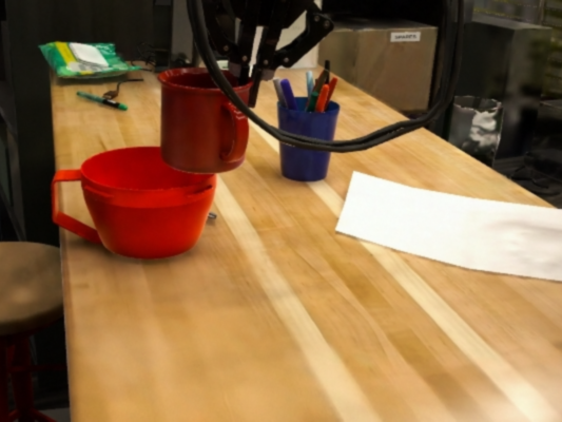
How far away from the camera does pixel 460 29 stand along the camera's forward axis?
0.591 m

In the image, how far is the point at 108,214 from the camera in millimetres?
702

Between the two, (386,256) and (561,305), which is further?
(386,256)

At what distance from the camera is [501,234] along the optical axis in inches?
33.00

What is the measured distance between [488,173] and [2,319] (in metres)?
0.798

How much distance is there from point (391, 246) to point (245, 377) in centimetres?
28.5

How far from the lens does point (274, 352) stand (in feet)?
1.947

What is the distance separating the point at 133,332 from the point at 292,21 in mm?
305

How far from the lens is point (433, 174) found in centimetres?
102.1

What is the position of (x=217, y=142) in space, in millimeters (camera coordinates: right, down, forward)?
(-57, -61, 667)

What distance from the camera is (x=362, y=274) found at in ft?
2.393

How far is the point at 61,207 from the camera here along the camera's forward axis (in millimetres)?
847

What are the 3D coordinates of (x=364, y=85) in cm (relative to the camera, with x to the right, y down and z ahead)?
(24.9, -37.4, 223.9)

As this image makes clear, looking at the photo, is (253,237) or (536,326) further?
(253,237)

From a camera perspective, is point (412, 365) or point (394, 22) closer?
point (412, 365)

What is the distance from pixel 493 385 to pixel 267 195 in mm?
417

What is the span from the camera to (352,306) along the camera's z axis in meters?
0.670
